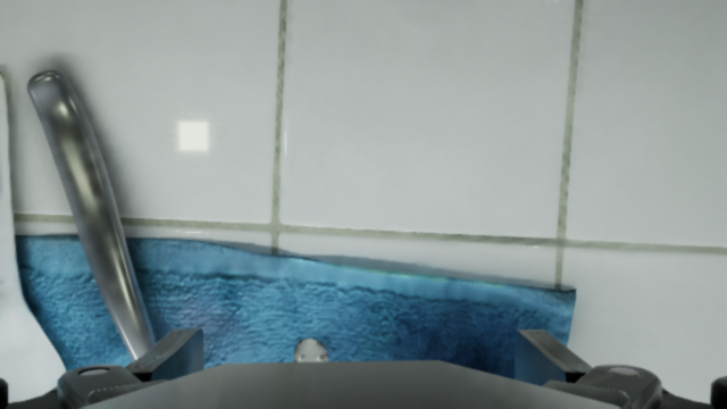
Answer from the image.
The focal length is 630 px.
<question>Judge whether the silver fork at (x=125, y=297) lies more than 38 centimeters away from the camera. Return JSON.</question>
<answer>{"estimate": false}</answer>
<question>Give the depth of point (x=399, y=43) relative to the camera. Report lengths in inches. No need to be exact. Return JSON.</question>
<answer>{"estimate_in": 9}</answer>
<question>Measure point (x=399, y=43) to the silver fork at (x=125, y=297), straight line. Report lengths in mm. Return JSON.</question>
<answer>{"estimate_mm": 137}</answer>
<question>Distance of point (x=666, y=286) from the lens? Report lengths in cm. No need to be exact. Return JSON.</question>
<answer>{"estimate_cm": 25}</answer>
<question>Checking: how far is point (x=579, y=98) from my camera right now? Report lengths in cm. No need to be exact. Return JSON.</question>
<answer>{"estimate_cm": 24}</answer>
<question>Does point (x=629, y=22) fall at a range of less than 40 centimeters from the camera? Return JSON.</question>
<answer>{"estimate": true}</answer>
